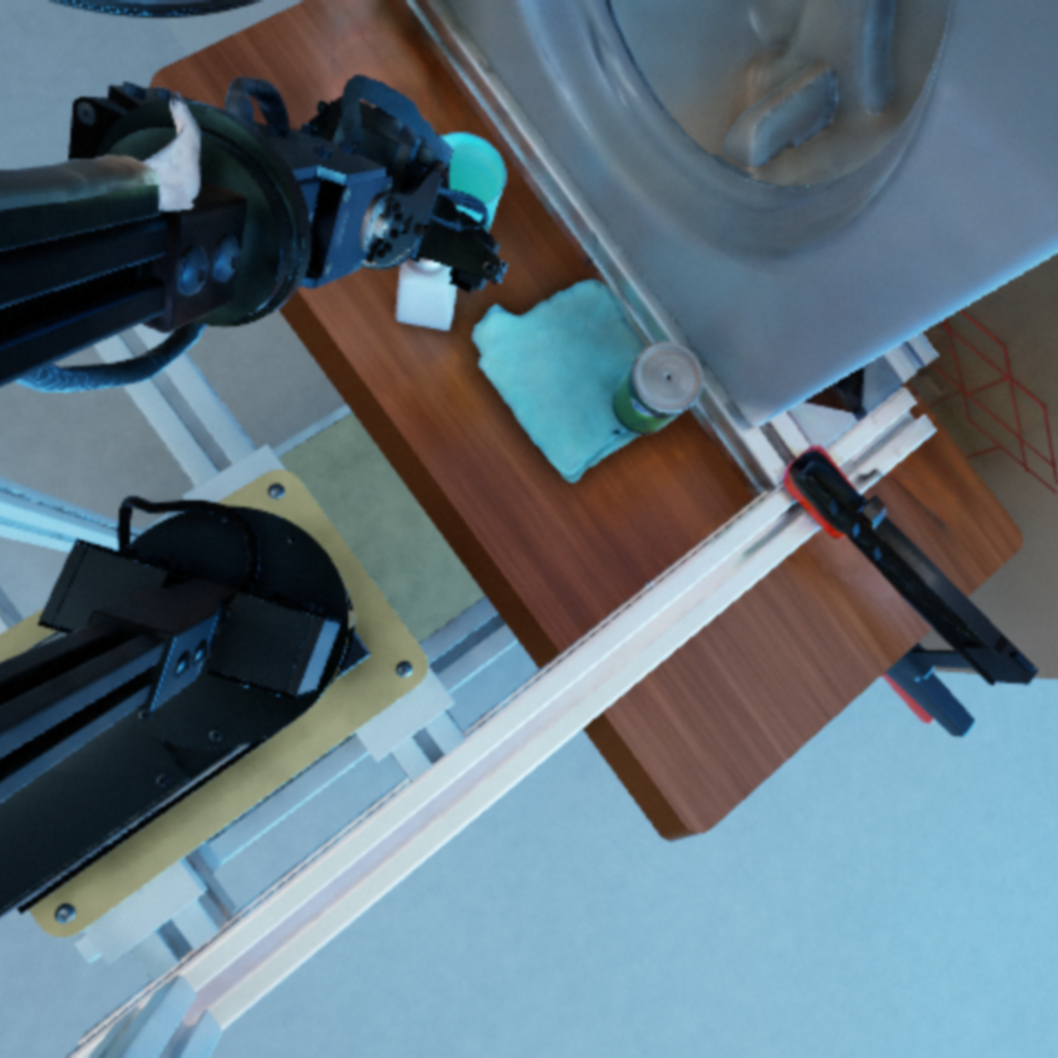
Q1. Compute the norm of the vector from the teal folded cloth located at (585, 344) to the grey washing machine located at (977, 203). Use centimetres. Roughly is fine.
A1. 28 cm

Q2. Compute the norm of the vector from the green can located at (662, 366) to the white container located at (430, 307). Use centimetres. Roughly is fine.
A2. 15 cm

Q3. Is the green can's width bigger than 9.7 cm?
A3. No

